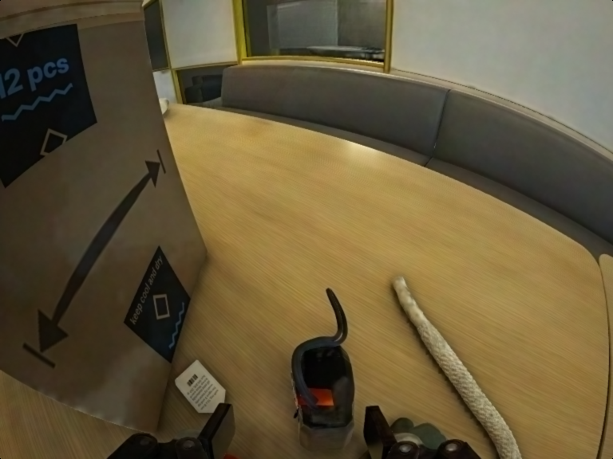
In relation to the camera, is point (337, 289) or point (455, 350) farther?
point (337, 289)

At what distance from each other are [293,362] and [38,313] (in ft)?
0.427

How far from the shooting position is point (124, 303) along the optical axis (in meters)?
0.141

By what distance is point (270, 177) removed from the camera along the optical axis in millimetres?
418

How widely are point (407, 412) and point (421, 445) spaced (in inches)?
4.00

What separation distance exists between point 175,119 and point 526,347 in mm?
977

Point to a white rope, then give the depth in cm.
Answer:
[444,359], 17.9 cm

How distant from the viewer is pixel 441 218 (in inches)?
13.07

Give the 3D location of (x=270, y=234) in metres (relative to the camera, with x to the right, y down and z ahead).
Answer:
(-0.044, 0.006, 0.318)

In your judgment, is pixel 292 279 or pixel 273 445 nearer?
pixel 273 445

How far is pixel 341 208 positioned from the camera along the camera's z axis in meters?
0.352

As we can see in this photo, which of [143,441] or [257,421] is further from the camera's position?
[257,421]

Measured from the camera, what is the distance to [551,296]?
0.219m

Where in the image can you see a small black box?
[318,420]

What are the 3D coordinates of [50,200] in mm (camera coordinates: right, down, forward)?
(-122, -14, 83)

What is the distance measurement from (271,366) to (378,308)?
112 mm

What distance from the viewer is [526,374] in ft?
0.531

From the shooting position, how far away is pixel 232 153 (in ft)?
1.622

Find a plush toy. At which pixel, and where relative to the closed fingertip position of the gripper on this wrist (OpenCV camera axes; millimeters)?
(209, 389), offset (-73, 22, 49)

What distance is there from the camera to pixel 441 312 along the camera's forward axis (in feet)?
0.746
